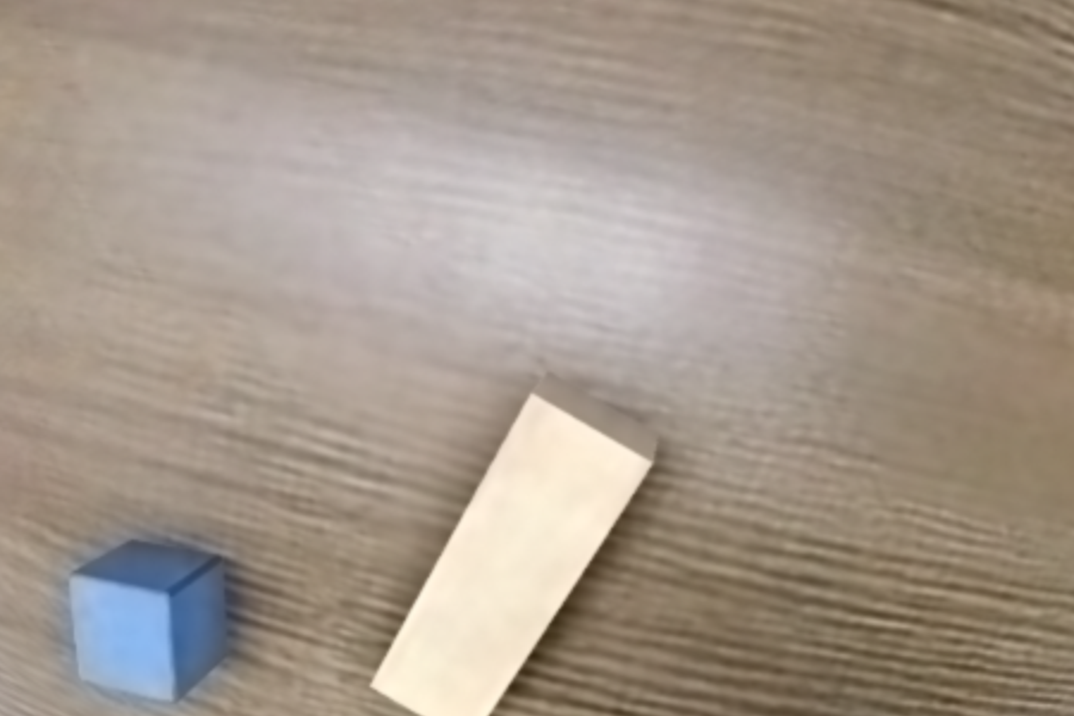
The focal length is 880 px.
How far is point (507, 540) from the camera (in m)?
0.19
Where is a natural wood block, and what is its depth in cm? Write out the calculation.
Position in the image: (464, 652)
Edges: (457, 527), (570, 592)
Size in the image = sqrt((570 - 457)^2 + (592 - 527)^2) = 130 px
Physical size: about 2.9 cm
Depth = focal length * physical size / size in the image = 880 * 2.9 / 130 = 19.6 cm
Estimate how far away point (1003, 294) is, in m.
0.19
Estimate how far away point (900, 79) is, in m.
0.19
